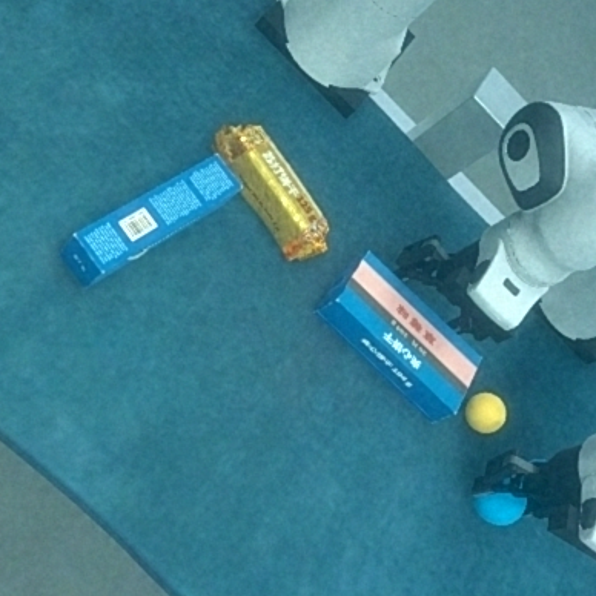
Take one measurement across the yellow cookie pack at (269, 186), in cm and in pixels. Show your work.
Actual size ≈ 18.1 cm
Edges: (225, 123), (316, 253)
Apparent size = √((316 − 225)² + (253 − 123)²) = 159 px
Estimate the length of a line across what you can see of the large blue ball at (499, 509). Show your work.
Actual size ≈ 5.5 cm
Edges: (476, 509), (525, 509)
Apparent size = 525 − 476 = 49 px
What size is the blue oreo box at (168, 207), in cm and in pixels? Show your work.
Actual size ≈ 20.8 cm
Edges: (69, 267), (230, 171)
Apparent size = √((230 − 69)² + (267 − 171)²) = 187 px
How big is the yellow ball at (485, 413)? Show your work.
Actual size ≈ 4.9 cm
Edges: (485, 393), (485, 432)
Apparent size = 432 − 393 = 39 px
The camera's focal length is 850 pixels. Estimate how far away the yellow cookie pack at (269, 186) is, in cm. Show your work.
Depth = focal length × actual size / apparent size = 850 × 18.1 / 159 = 96.8 cm
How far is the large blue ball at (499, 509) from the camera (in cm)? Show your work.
Depth = focal length × actual size / apparent size = 850 × 5.5 / 49 = 95.4 cm
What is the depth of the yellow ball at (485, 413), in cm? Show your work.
Depth = focal length × actual size / apparent size = 850 × 4.9 / 39 = 106.8 cm
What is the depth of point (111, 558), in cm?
150.1
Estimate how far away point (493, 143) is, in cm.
132.2
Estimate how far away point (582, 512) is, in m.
0.837
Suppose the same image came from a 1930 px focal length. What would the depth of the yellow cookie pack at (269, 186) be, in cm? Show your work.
Depth = focal length × actual size / apparent size = 1930 × 18.1 / 159 = 219.7 cm
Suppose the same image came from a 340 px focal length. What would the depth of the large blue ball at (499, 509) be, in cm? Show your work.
Depth = focal length × actual size / apparent size = 340 × 5.5 / 49 = 38.2 cm
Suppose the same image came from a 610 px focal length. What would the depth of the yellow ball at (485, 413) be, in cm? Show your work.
Depth = focal length × actual size / apparent size = 610 × 4.9 / 39 = 76.6 cm
